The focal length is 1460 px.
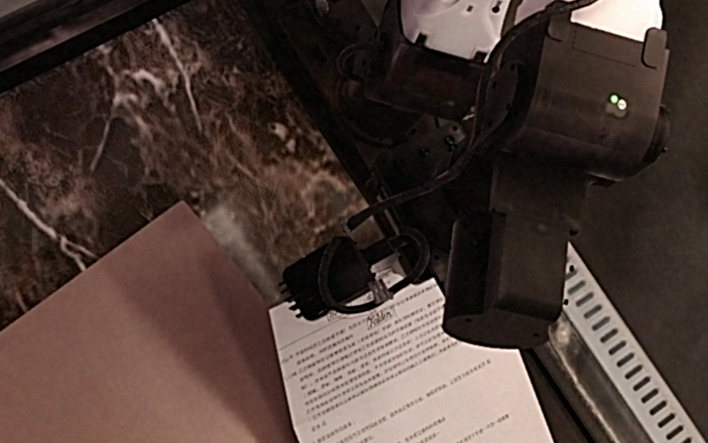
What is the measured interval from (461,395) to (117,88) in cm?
33.6

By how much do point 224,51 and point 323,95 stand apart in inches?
3.27

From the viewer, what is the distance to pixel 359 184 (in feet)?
3.635

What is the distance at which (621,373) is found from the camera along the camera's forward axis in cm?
112.5

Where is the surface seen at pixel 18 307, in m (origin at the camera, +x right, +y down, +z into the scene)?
(-0.229, 0.059, 0.989)

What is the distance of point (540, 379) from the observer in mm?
1105

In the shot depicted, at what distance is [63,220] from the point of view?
1021 millimetres

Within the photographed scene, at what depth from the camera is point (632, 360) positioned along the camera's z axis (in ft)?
3.716

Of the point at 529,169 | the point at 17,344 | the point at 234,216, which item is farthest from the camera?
the point at 234,216

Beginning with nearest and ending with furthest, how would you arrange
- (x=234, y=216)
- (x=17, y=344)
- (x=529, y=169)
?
(x=529, y=169) < (x=17, y=344) < (x=234, y=216)

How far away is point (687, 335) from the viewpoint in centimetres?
115.8

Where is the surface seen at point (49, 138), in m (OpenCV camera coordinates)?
(-0.218, -0.059, 1.037)

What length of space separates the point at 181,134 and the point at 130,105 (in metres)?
0.043

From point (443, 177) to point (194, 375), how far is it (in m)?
0.299

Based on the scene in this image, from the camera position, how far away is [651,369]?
3.726 ft

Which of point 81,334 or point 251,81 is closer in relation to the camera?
point 81,334

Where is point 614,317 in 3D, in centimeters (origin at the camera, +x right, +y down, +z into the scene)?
(20.1, 7.4, 114.0)

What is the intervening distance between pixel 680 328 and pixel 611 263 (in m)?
0.074

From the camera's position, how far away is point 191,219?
1051 millimetres

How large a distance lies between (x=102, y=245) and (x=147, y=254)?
1.26 inches

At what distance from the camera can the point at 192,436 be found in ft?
3.278

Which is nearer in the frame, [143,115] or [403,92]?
[403,92]
